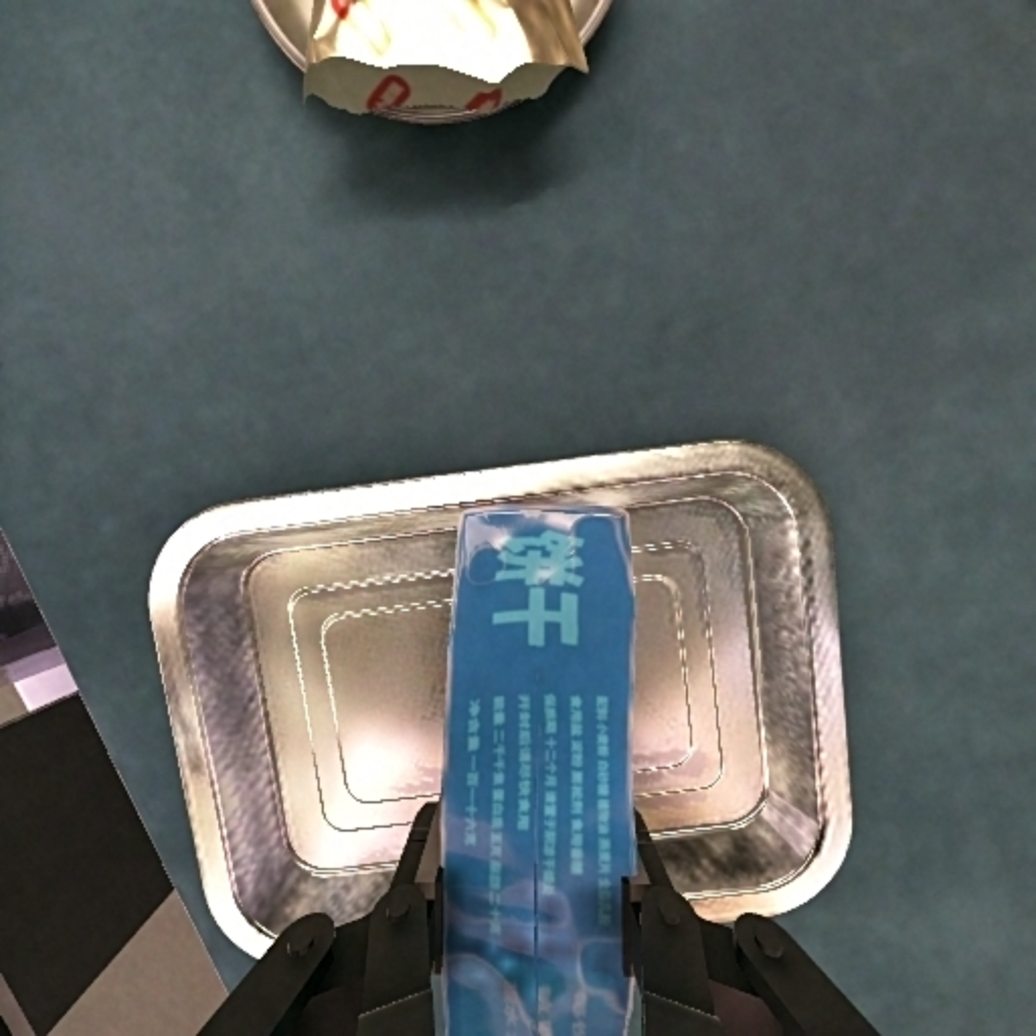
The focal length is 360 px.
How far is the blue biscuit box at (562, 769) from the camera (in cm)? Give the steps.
Physical size ≈ 4.8 cm
Opposite edges: (443, 769), (633, 769)
Size in the image = 633 - 443 = 190 px
Depth = focal length · physical size / size in the image = 360 · 4.8 / 190 = 9.1 cm
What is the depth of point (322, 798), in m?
0.154
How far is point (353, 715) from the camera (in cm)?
15.1
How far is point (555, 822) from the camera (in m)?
0.090
